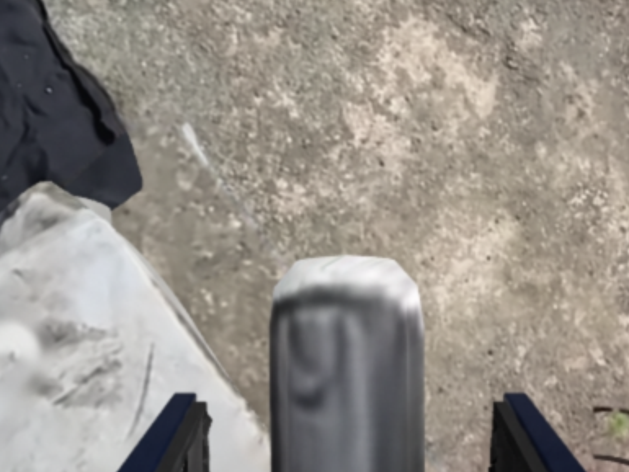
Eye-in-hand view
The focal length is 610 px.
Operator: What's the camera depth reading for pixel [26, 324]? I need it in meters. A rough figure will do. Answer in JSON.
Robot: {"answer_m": 0.38}
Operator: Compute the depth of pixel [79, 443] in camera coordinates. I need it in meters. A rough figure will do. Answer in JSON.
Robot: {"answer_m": 0.38}
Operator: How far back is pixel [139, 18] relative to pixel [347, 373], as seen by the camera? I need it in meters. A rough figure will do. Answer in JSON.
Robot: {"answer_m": 0.57}
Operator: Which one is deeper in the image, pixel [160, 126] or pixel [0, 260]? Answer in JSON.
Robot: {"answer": "pixel [160, 126]"}
